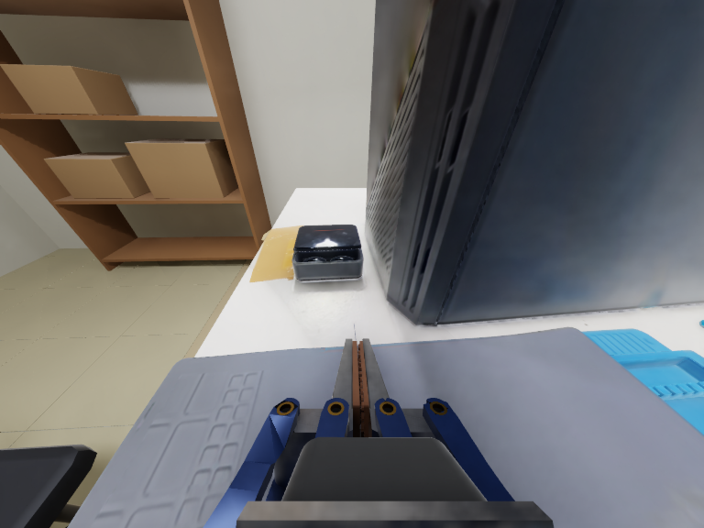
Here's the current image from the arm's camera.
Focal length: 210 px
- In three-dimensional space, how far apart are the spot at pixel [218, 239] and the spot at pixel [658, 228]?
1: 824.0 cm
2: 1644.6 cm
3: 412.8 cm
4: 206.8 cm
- 4
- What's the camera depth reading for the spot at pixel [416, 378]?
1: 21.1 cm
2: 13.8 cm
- 2
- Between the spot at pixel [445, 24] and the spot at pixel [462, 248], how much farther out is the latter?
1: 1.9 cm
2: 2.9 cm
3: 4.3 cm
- 3
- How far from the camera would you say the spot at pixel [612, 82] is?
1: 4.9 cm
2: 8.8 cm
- 2
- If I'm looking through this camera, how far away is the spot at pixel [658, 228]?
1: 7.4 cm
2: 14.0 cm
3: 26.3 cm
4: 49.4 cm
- 2
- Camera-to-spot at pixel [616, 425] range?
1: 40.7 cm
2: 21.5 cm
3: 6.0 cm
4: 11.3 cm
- 4
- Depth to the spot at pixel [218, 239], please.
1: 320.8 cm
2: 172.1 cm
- 2
